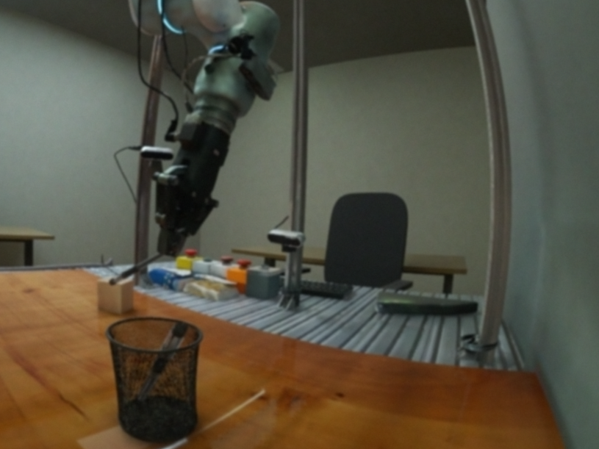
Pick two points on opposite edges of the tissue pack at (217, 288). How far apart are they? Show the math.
Actual size ≈ 13.3 cm
Endpoints: (191, 281), (239, 295)
Apparent size = √((239 - 191)² + (295 - 281)²) = 50 px
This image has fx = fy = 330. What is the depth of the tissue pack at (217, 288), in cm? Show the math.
Distance from the camera = focal length × actual size / apparent size = 330 × 13.3 / 50 = 87.8 cm
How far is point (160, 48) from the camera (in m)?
0.90
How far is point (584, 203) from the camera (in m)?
0.23
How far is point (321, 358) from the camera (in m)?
0.46
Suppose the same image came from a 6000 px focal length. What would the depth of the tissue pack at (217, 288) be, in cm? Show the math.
Distance from the camera = focal length × actual size / apparent size = 6000 × 13.3 / 50 = 1596.0 cm
